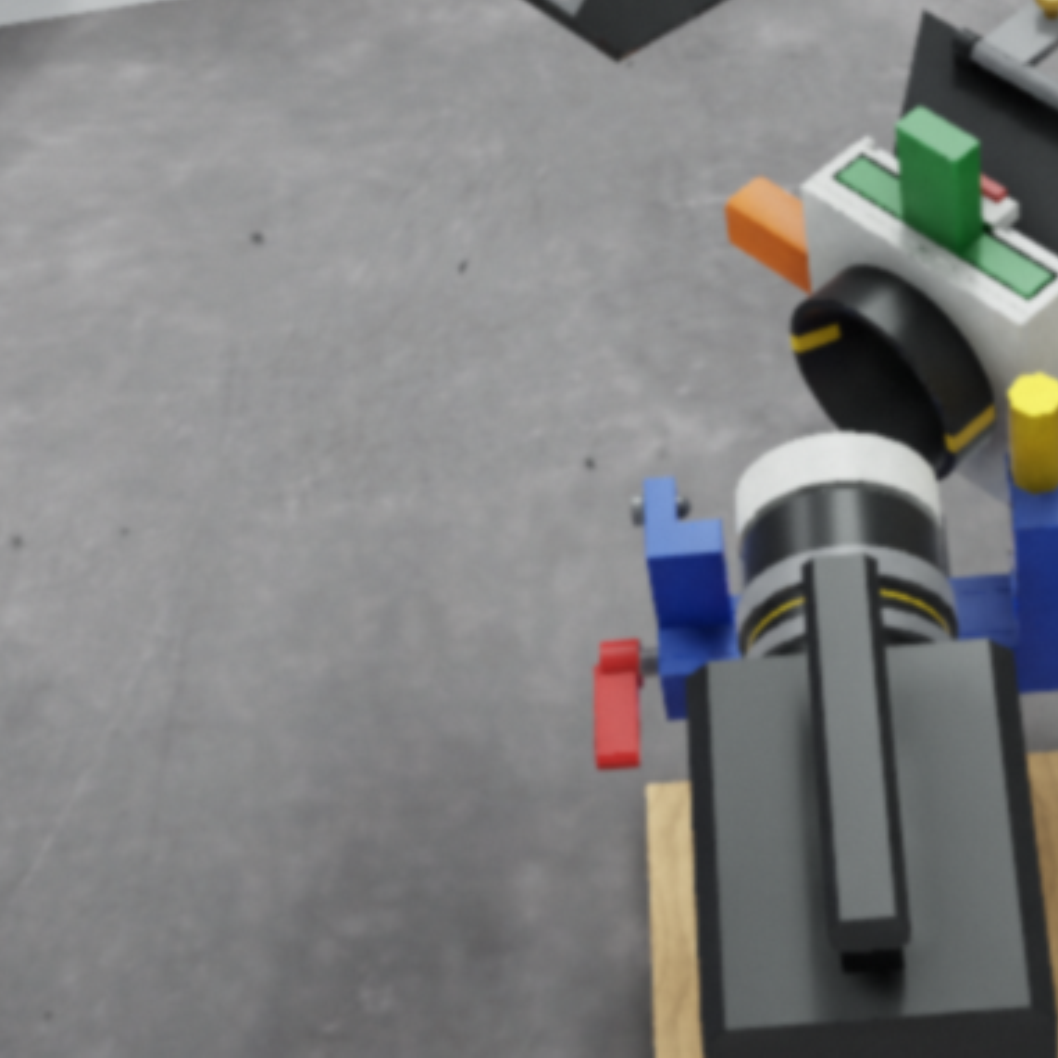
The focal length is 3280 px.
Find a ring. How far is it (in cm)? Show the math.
Pixel: (920, 387)
Edges: (813, 293), (972, 452)
Apparent size = √((972 - 813)² + (452 - 293)²) = 225 px
Actual size ≈ 6.1 cm
Distance = focal length × actual size / apparent size = 3280 × 6.1 / 225 = 88.9 cm
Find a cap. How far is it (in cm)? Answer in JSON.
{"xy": [798, 476], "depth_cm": 85.0}
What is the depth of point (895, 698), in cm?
78.2
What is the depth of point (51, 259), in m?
1.176
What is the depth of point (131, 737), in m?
1.041
